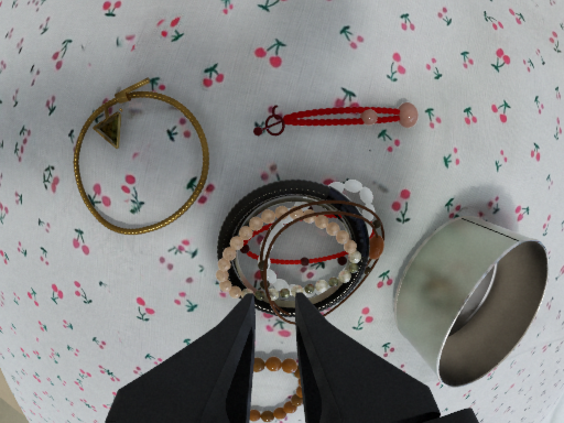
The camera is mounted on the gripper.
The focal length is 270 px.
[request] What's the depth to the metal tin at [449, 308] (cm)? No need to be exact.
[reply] 11 centimeters, roughly.
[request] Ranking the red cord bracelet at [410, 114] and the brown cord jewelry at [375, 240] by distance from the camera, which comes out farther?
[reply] The farther one is the brown cord jewelry.
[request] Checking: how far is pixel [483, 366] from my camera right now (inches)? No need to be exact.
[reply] It's 5 inches away.
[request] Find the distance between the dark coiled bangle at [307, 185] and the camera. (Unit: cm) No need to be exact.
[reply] The dark coiled bangle at [307, 185] sits about 12 centimeters away.
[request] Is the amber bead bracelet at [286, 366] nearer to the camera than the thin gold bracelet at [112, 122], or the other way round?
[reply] The closer one is the thin gold bracelet.
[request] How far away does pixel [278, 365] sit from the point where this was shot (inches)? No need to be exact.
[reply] The depth is 6 inches.
